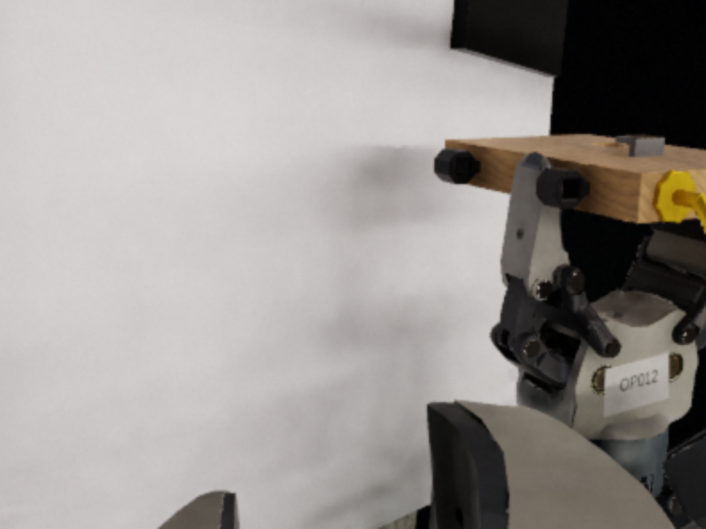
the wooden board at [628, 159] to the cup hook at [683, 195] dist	4.3 cm.
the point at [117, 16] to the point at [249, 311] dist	14.1 cm.
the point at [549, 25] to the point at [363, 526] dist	31.6 cm.
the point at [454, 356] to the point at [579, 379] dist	19.5 cm.
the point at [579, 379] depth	42.0 cm.
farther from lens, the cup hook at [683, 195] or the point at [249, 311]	The point at [249, 311].
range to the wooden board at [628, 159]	40.8 cm.
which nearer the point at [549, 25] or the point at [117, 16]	The point at [117, 16].
